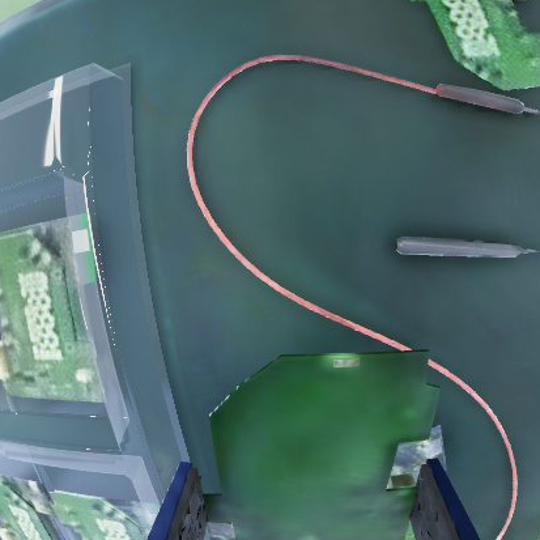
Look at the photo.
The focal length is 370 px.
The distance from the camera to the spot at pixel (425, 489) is 8.7 cm.
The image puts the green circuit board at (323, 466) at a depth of 9.2 cm.
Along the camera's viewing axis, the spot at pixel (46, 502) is 16.4 cm out.
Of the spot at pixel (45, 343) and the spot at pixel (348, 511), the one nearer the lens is the spot at pixel (348, 511).
